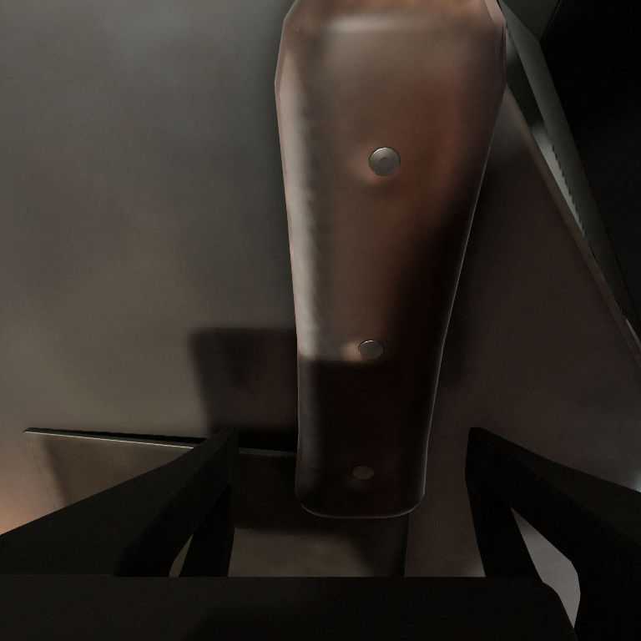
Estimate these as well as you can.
1. Check whether the distance from the camera to the surface at (129, 316) is below 0.32 metres. (yes/no)
Yes
2. How far do you reckon the surface at (201, 598) is from the surface at (555, 407)? No need to be exact.
0.12 metres
3. What's the depth of the surface at (555, 407) in this frame? No need to be exact.
0.16 metres
4. How much deeper does the surface at (245, 446) sit in the image than the surface at (201, 598)? No need to be exact.
0.10 metres
